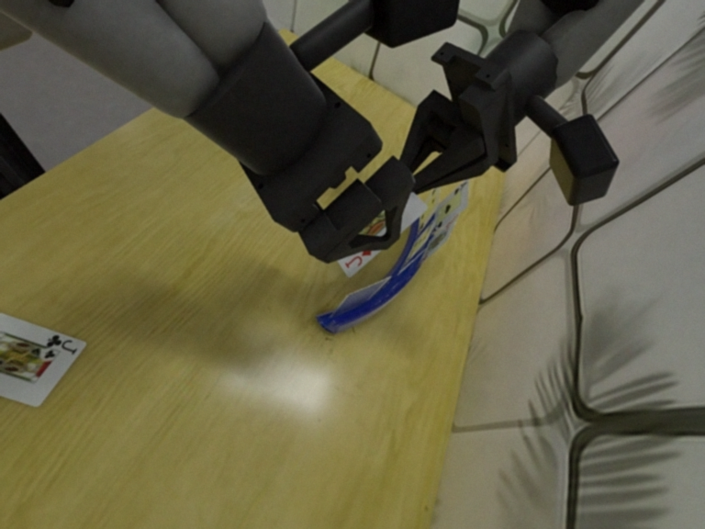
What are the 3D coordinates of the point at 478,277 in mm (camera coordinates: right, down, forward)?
(214, 23, 520)

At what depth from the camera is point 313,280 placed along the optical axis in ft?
1.391

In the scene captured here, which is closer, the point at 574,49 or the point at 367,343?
the point at 574,49

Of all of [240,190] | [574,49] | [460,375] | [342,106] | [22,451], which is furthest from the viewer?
[240,190]

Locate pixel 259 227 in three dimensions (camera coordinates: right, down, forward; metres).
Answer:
(-0.133, -0.053, 0.437)

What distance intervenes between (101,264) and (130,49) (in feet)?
1.085

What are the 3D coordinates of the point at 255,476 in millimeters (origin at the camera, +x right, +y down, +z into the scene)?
(-97, 211, 306)

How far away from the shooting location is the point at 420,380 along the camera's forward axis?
0.404m

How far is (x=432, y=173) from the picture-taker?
0.241 m

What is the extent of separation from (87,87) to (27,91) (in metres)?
0.205

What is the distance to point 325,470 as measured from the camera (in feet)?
1.068

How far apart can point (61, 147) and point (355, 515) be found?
1.606 metres

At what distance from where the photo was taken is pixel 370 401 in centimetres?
37.2

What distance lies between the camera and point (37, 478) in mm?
260

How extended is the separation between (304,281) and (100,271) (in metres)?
0.233

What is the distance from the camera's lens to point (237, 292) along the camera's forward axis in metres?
0.385

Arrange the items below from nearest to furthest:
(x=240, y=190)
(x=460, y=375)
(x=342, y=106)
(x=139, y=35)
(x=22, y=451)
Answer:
(x=139, y=35)
(x=342, y=106)
(x=22, y=451)
(x=460, y=375)
(x=240, y=190)

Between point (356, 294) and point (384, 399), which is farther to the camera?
point (384, 399)

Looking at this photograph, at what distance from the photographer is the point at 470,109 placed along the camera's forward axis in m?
0.205

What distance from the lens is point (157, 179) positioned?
423mm

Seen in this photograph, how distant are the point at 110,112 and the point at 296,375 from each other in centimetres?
159.9

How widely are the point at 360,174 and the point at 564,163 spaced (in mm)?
386

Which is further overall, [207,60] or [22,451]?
[22,451]
